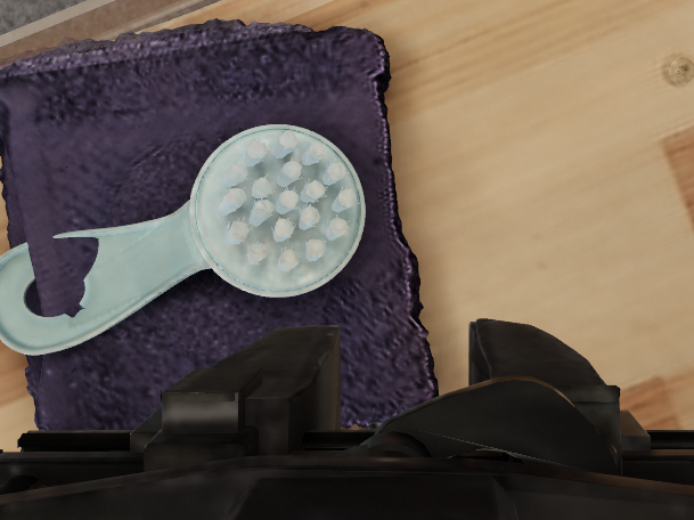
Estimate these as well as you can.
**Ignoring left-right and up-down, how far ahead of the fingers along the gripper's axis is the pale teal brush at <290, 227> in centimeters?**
2.7 centimetres

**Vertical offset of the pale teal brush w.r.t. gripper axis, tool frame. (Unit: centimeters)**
up 2.7 centimetres

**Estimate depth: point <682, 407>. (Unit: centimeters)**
20.9 centimetres

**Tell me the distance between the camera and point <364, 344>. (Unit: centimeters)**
19.8 centimetres

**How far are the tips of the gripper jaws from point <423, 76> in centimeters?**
8.9 centimetres

